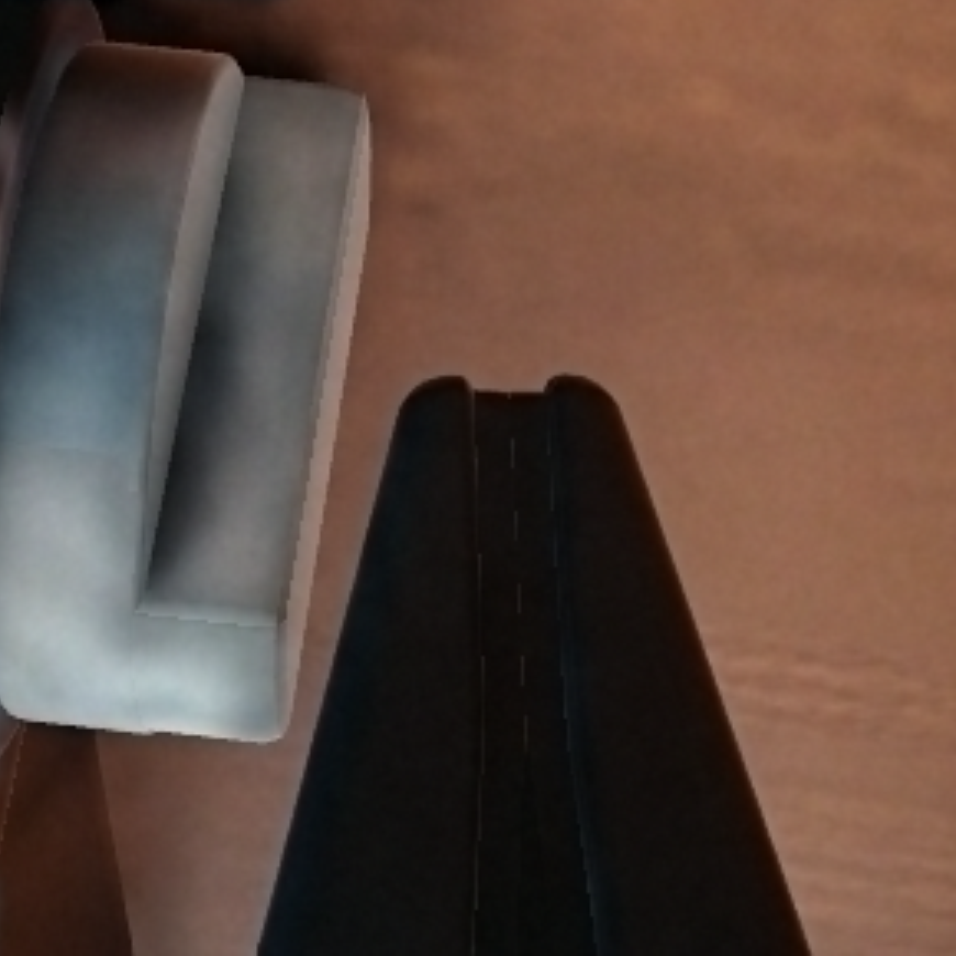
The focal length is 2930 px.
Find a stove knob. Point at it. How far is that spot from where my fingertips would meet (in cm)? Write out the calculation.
Where the fingertips would meet: at (513, 518), depth ≈ 8.9 cm
Stove knob: at (206, 466), depth ≈ 11.4 cm
Forward = object depth − fingertip depth = 11.4 − 8.9 = 2.5 cm
Right of the fingertips ≈ -1.1 cm
Down from the fingertips ≈ 0.0 cm
Straight-line distance = √(forward² + right² + down²) = √(2.5² + (-1.1)² + 0.0²) = 2.7 cm
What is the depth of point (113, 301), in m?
0.109
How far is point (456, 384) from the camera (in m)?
0.084
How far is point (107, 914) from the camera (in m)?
0.205
